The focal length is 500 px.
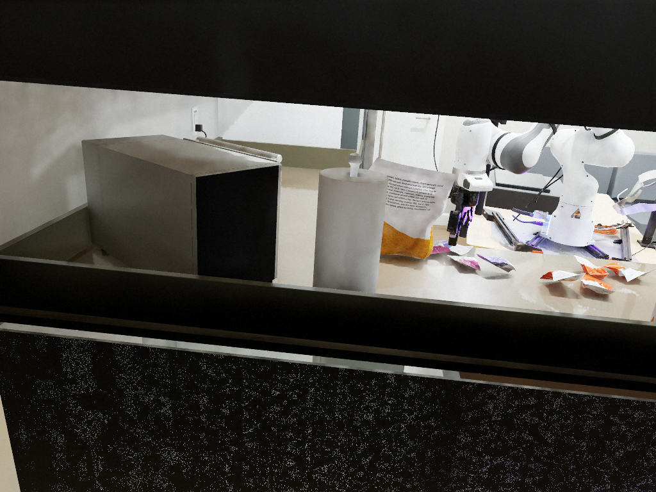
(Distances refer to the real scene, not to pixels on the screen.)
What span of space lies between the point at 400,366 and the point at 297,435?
2.279 ft

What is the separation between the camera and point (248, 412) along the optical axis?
100.6 cm

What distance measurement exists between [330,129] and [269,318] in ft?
5.074

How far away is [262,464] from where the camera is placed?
105.0 centimetres

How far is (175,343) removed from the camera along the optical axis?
81.24 inches

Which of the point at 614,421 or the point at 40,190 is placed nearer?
the point at 614,421

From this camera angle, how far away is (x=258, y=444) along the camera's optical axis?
3.390 feet

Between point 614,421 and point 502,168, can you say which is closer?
point 614,421

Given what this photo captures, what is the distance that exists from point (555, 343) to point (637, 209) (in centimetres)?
127.0

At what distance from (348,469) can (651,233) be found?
1562 mm

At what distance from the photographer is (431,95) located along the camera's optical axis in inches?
29.38

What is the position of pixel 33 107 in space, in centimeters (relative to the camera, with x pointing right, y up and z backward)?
(-63.2, 29.8, -107.2)

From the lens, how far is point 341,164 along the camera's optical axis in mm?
2355

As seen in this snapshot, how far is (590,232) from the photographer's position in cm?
176.0

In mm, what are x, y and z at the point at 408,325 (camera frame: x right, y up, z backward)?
(147, -145, -914)

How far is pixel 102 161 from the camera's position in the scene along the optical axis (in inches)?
45.68

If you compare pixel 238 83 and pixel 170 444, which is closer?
pixel 238 83
